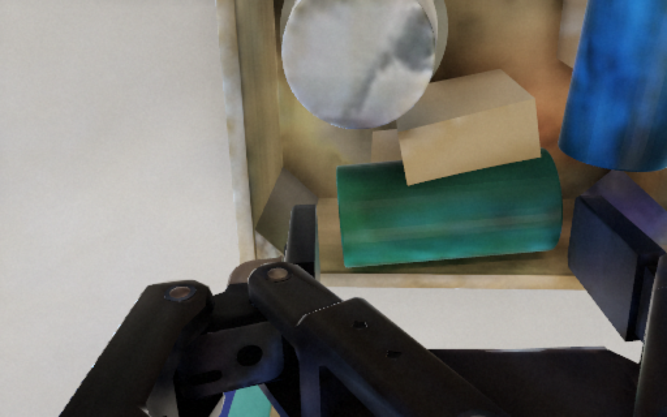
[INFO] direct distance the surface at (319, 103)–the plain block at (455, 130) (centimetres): 3.9
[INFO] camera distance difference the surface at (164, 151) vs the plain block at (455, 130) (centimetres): 7.3
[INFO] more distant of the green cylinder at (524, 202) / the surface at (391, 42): green cylinder at (524, 202)
